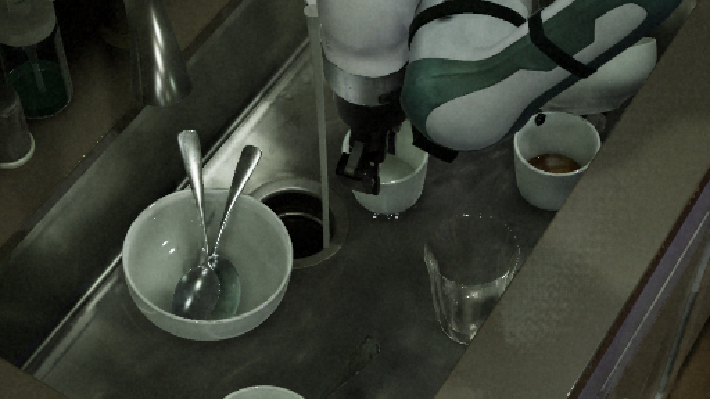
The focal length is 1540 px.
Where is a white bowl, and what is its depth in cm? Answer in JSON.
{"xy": [240, 277], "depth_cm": 149.0}
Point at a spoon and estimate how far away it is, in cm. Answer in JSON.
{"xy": [250, 151], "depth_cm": 154.0}
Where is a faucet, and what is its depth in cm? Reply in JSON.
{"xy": [153, 67], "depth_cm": 123.8}
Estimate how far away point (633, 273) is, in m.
1.329
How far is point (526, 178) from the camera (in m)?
1.566
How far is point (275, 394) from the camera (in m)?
1.386
